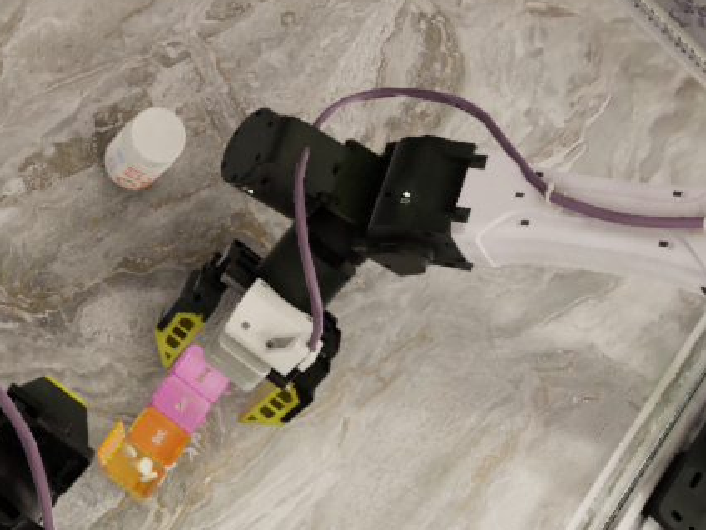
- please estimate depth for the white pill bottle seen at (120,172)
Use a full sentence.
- Relative to the camera, the white pill bottle seen at (120,172) sits at a depth of 109.3 cm.
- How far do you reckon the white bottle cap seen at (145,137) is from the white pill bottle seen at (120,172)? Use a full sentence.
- A string stretched from the white bottle cap seen at (145,137) to the white pill bottle seen at (120,172) would measure 5.5 cm.
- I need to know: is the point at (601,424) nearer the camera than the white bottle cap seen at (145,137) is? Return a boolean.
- False
